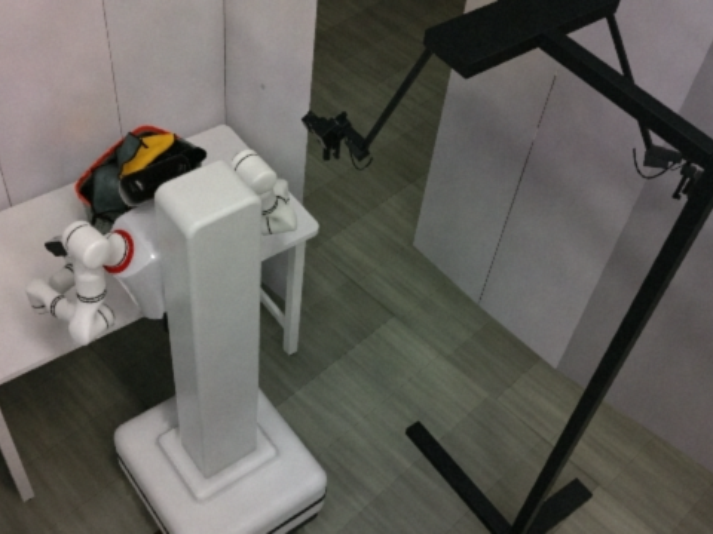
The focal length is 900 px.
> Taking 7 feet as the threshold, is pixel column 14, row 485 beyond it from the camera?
Yes.
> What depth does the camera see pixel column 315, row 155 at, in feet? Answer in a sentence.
Measured from the camera, pixel column 315, row 155 is 13.9 feet away.
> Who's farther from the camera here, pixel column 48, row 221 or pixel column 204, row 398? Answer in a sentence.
Comparing how far pixel column 48, row 221 and pixel column 204, row 398 are from the camera, the farther is pixel column 48, row 221.
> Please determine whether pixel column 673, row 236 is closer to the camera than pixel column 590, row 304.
Yes.
